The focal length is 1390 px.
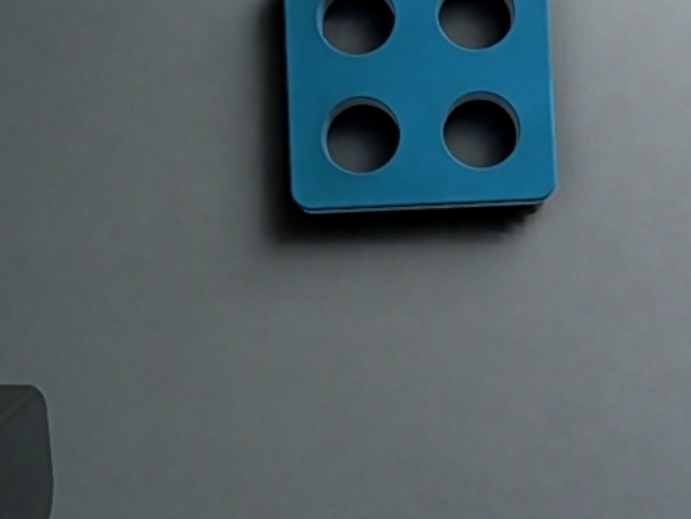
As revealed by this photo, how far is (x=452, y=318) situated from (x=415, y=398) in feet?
0.050

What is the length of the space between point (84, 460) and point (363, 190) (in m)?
0.067

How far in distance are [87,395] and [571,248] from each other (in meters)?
0.087

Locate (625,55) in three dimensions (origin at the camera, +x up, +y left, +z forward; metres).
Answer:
(0.035, -0.049, 0.239)

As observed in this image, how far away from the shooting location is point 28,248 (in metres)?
0.245

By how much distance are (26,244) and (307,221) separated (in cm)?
4.9

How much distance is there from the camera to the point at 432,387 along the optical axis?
239 millimetres

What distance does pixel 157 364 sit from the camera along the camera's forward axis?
243 mm

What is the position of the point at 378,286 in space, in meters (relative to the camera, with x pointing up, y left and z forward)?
(-0.005, -0.006, 0.241)

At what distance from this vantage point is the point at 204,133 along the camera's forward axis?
24.3 centimetres

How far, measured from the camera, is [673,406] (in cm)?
23.7

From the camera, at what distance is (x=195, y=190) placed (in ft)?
0.798

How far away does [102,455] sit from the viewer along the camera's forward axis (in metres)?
0.243

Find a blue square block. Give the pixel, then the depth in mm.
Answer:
(419, 90), 232 mm

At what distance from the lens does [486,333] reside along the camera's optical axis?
0.784ft
